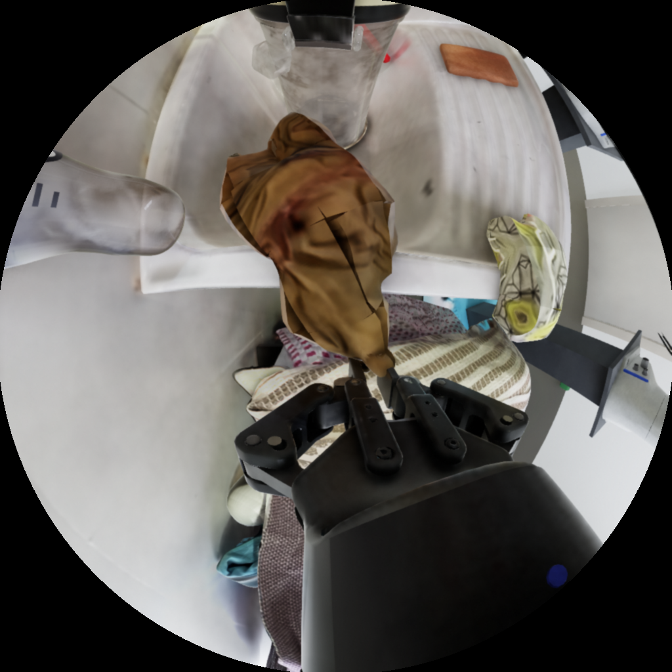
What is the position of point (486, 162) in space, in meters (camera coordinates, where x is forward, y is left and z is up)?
(0.167, -0.164, 0.189)

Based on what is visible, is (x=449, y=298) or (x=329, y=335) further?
(x=449, y=298)

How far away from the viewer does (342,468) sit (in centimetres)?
6.7

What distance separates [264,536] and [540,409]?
187.4 cm

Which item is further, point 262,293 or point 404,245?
point 262,293

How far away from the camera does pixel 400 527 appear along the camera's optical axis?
0.03 m

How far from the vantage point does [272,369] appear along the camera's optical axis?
0.33 m

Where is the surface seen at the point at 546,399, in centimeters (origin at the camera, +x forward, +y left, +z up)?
(116.4, -153.6, -46.1)

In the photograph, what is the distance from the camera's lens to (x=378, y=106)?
0.29 meters

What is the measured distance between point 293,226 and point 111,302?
0.541 feet

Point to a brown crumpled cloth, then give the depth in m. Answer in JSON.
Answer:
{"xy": [294, 193], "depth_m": 0.098}

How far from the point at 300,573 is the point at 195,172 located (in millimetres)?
503

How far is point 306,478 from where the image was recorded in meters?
0.06

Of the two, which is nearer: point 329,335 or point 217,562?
point 329,335

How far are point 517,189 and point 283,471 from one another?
0.32m

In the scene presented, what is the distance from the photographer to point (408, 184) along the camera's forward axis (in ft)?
0.86

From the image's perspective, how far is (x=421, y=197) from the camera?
9.31 inches

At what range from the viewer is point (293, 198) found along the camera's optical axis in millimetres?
98
